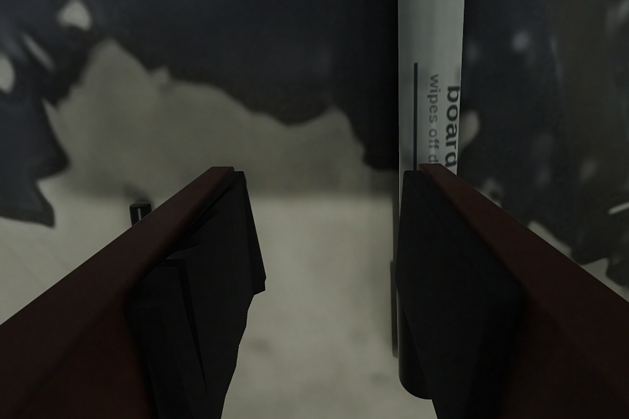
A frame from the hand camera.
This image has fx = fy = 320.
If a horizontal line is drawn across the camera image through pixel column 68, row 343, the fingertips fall above it.
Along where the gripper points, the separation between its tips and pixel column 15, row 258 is 48 mm.
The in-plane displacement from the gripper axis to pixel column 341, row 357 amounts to 6 mm right and 83 mm down.
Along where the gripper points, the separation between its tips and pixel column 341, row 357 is 40 mm.
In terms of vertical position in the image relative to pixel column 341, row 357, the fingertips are further up.
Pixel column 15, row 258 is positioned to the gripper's left.
